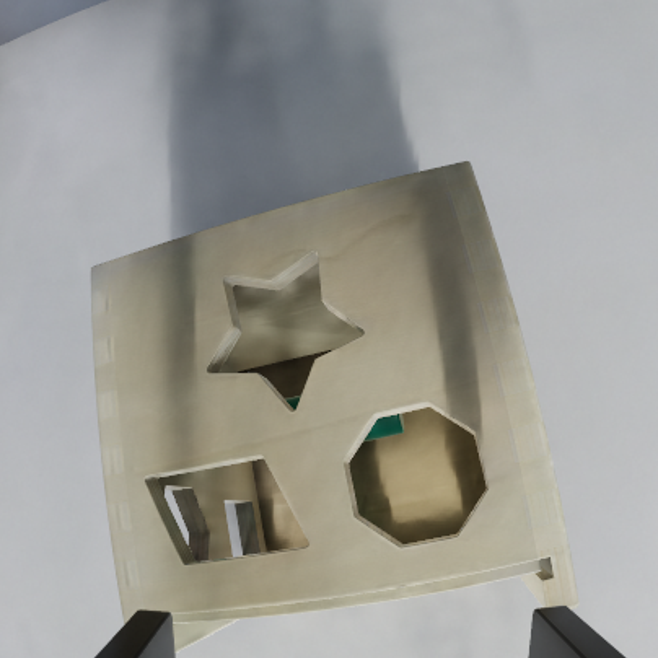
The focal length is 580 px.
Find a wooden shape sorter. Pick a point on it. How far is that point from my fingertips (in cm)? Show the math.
Where the fingertips would meet: at (353, 648), depth ≈ 11.5 cm
Wooden shape sorter: at (416, 318), depth ≈ 17.1 cm
Forward = object depth - fingertip depth = 17.1 - 11.5 = 5.6 cm
Right of the fingertips ≈ 2.1 cm
Down from the fingertips ≈ -7.4 cm
Straight-line distance = √(forward² + right² + down²) = √(5.6² + 2.1² + (-7.4)²) = 9.5 cm
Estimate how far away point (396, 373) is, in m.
0.17
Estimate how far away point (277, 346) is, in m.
0.29
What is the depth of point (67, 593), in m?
0.32
